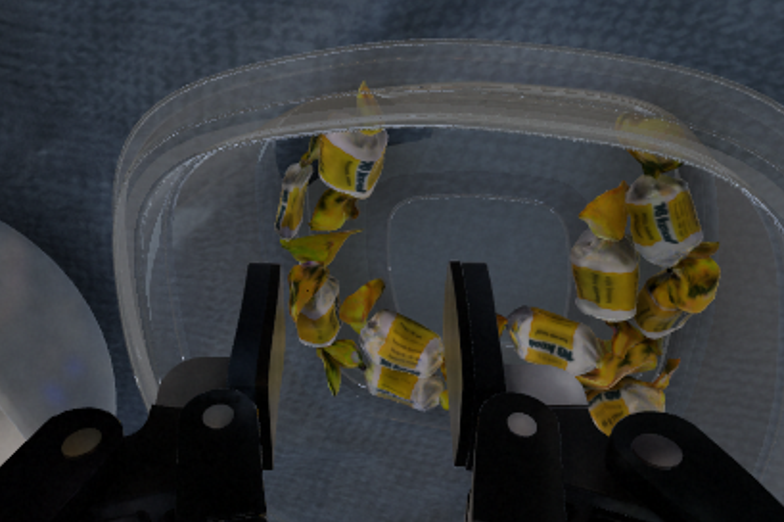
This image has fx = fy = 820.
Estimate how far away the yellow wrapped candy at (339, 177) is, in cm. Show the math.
Physical size ≈ 1.6 cm
Edges: (320, 175), (375, 183)
Size in pixels = √((375 − 320)² + (183 − 175)²) = 56 px
Distance from the camera = focal length × physical size / size in pixels = 820 × 1.6 / 56 = 23.4 cm
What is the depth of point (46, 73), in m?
0.250
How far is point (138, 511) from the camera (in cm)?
12.0
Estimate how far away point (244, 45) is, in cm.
22.7
